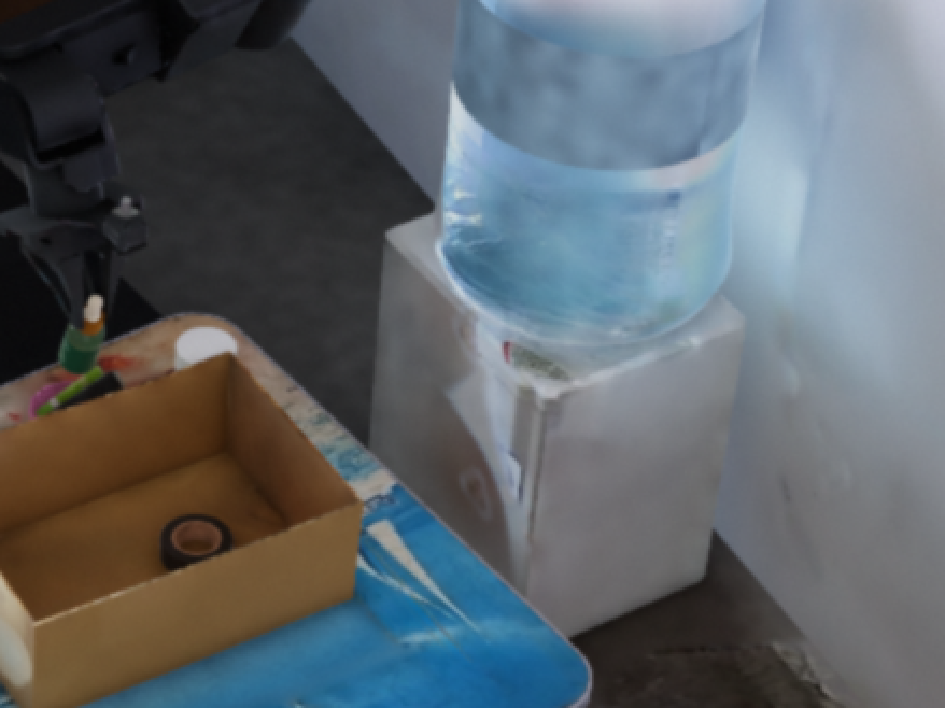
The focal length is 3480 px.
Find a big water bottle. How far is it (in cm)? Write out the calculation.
Location: (625, 95)
Edge pixels: (452, 90), (744, 123)
Size in pixels = √((744 − 452)² + (123 − 90)²) = 294 px
Actual size ≈ 26.4 cm
Depth = focal length × actual size / size in pixels = 3480 × 26.4 / 294 = 312.5 cm
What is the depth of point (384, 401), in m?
3.466
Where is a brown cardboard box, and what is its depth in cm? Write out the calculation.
Location: (100, 476)
Edge pixels: (88, 400), (190, 662)
Size in pixels = √((190 − 88)² + (662 − 400)²) = 281 px
Actual size ≈ 23.6 cm
Depth = focal length × actual size / size in pixels = 3480 × 23.6 / 281 = 292.3 cm
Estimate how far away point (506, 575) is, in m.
3.359
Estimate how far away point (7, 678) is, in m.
2.688
